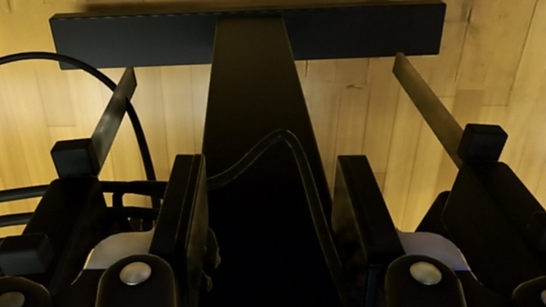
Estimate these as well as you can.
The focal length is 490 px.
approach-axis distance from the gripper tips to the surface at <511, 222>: 5cm.
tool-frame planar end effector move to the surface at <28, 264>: 9cm to the left; 5cm down.
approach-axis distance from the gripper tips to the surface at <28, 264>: 3cm.
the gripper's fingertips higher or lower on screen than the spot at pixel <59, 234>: Higher.
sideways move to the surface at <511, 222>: 10cm to the right.
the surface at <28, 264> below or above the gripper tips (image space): Below.
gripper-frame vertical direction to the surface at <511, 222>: Down.
